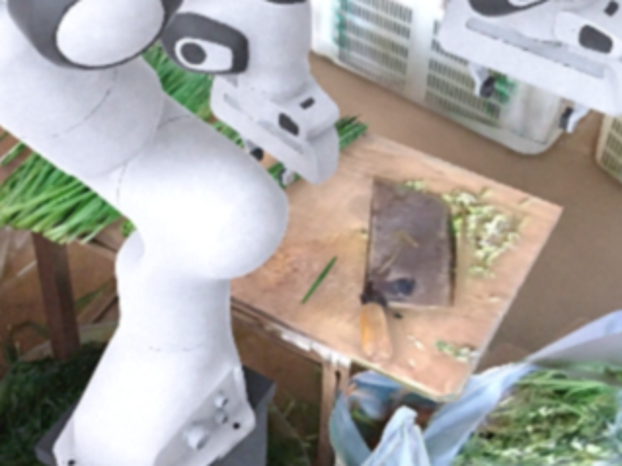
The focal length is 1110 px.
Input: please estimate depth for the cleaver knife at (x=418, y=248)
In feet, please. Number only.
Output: 4.6
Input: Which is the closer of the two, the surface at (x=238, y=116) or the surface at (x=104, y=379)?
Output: surface at (x=104, y=379)
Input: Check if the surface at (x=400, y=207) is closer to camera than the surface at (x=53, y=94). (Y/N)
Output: N.
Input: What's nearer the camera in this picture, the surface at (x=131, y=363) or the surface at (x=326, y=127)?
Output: surface at (x=131, y=363)
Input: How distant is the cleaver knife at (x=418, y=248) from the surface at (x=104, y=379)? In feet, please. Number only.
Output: 1.5
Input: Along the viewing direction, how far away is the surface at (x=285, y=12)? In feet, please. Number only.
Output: 4.1
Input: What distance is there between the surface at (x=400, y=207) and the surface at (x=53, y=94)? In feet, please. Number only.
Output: 2.5
